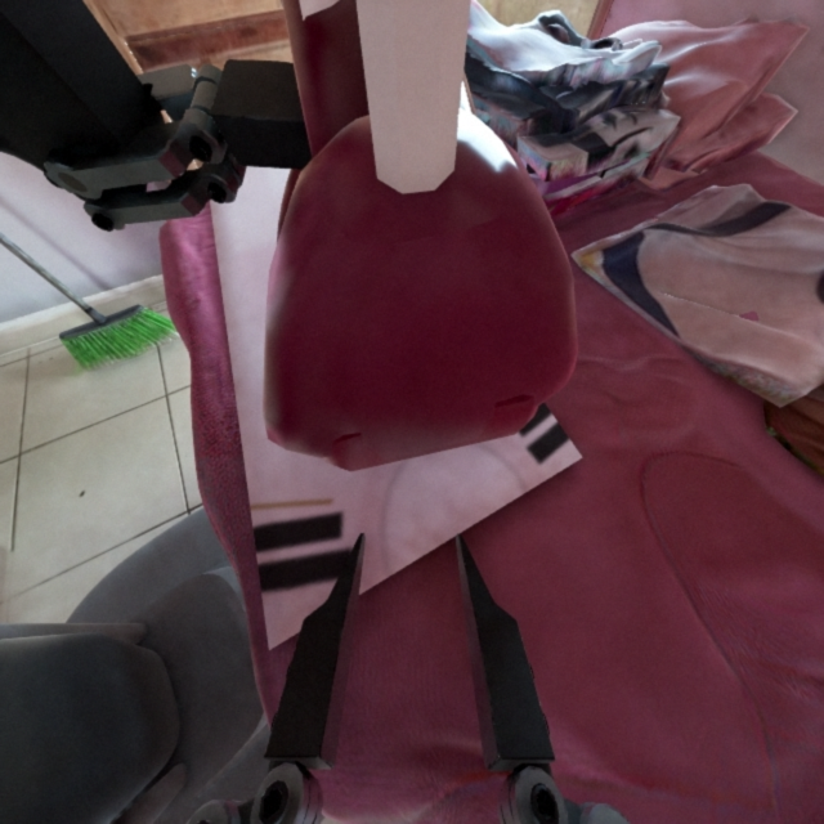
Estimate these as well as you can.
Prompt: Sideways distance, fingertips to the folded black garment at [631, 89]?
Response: 194 mm right.

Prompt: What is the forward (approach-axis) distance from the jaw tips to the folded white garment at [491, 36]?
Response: 316 mm.

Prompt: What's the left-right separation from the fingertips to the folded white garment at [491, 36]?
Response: 72 mm right.

